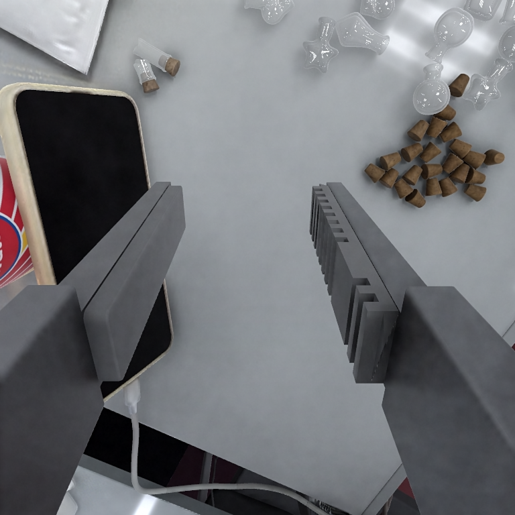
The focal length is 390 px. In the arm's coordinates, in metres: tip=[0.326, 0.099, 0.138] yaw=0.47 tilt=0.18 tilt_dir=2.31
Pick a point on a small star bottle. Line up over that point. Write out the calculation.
Small star bottle: at (480, 92)
Spot straight below the gripper: (264, 166)
Gap right in the picture ≈ 0.114 m
Gap up in the picture ≈ 0.040 m
Picture right, in the arm's axes = (cos(yaw), sin(yaw)) = (cos(0.47), sin(0.47)) = (0.892, 0.453)
Picture up, in the arm's axes = (-sin(yaw), cos(yaw)) = (-0.453, 0.892)
Move = gap right * picture right + gap up * picture up = 0.114 * (0.892, 0.453) + 0.040 * (-0.453, 0.892) = (0.084, 0.087) m
Target = tip + move = (0.326, 0.099) + (0.084, 0.087) = (0.410, 0.186) m
Distance to move = sqrt(0.084^2 + 0.087^2) = 0.121 m
Lined up to begin with (within 0.02 m)? 0.121 >= 0.02, so no
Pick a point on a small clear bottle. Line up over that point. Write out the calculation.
Small clear bottle: at (360, 35)
Spot straight below the gripper: (264, 166)
Gap right in the picture ≈ 0.048 m
Gap up in the picture ≈ 0.066 m
Picture right, in the arm's axes = (cos(yaw), sin(yaw)) = (cos(0.47), sin(0.47)) = (0.892, 0.453)
Picture up, in the arm's axes = (-sin(yaw), cos(yaw)) = (-0.453, 0.892)
Move = gap right * picture right + gap up * picture up = 0.048 * (0.892, 0.453) + 0.066 * (-0.453, 0.892) = (0.013, 0.081) m
Target = tip + move = (0.326, 0.099) + (0.013, 0.081) = (0.339, 0.180) m
Distance to move = sqrt(0.013^2 + 0.081^2) = 0.082 m
Lined up to begin with (within 0.02 m)? 0.082 >= 0.02, so no
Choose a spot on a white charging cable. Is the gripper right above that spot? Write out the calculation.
White charging cable: at (132, 394)
Spot straight below the gripper: (264, 166)
Gap right in the picture ≈ -0.078 m
Gap up in the picture ≈ -0.133 m
Picture right, in the arm's axes = (cos(yaw), sin(yaw)) = (cos(0.47), sin(0.47)) = (0.892, 0.453)
Picture up, in the arm's axes = (-sin(yaw), cos(yaw)) = (-0.453, 0.892)
Move = gap right * picture right + gap up * picture up = -0.078 * (0.892, 0.453) + (-0.133) * (-0.453, 0.892) = (-0.009, -0.154) m
Target = tip + move = (0.326, 0.099) + (-0.009, -0.154) = (0.317, -0.055) m
Distance to move = sqrt((-0.009)^2 + (-0.154)^2) = 0.154 m
Lined up (within 0.02 m)? 0.154 >= 0.02, so no
